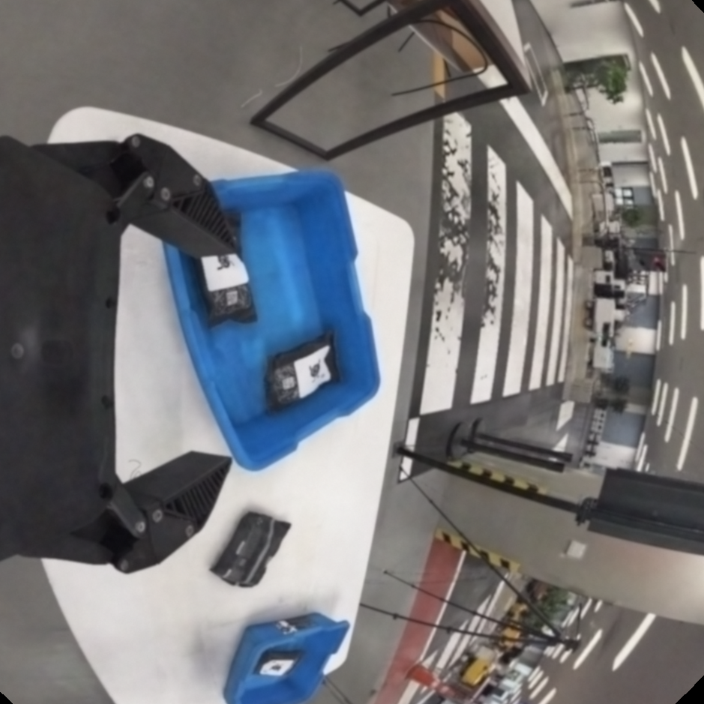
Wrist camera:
1. Tell me how far into the scene the blue tray located at (309,628) sits, measured from the camera. I need it in metres. Just the number.
0.480
2. Tell me how far into the scene the black packet located at (289,382) sits, measured from the camera. I need it in metres. Just the number.
0.428
3. Tell me how far into the scene pixel (202,585) sits, measured from the camera. I need it in metres. Just the number.
0.401
4. Tell me how far into the scene pixel (271,56) sits, measured from the camera. I need it in metres. Just the number.
1.044
5. Tell me how far into the scene pixel (211,408) sits, measured from the camera. I need it in metres. Just the number.
0.326
6. Tell me how far into the scene pixel (223,304) sits, measured from the camera. I need it in metres. Just the number.
0.348
7. I'm trying to figure out if pixel (337,478) or pixel (231,441) is closer to the camera. Which?
pixel (231,441)
